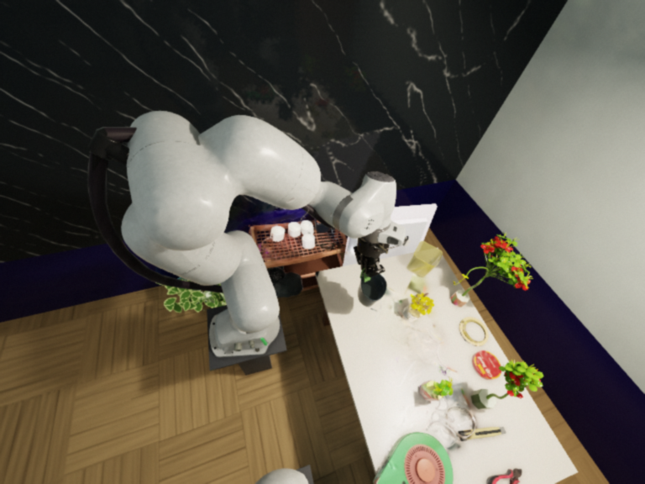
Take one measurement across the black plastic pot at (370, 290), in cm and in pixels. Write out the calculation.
Actual size: about 8.5 cm
Edge pixels: (357, 290), (385, 290)
Size in pixels = 385 - 357 = 28 px
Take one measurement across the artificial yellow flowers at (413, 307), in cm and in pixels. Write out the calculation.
Actual size: about 11.3 cm
Edge pixels: (403, 314), (429, 298)
Size in pixels = sqrt((429 - 403)^2 + (314 - 298)^2) = 31 px
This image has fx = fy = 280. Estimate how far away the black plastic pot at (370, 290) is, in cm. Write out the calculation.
Depth = focal length * actual size / size in pixels = 280 * 8.5 / 28 = 85.0 cm
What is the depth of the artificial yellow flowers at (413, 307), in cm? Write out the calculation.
Depth = focal length * actual size / size in pixels = 280 * 11.3 / 31 = 102.1 cm
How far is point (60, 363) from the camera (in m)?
1.154
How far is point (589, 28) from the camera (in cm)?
86.2
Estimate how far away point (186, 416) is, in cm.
108.7
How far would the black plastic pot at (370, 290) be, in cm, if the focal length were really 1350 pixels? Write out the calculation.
Depth = focal length * actual size / size in pixels = 1350 * 8.5 / 28 = 409.8 cm
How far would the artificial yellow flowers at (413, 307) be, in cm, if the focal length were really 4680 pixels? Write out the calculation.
Depth = focal length * actual size / size in pixels = 4680 * 11.3 / 31 = 1705.9 cm
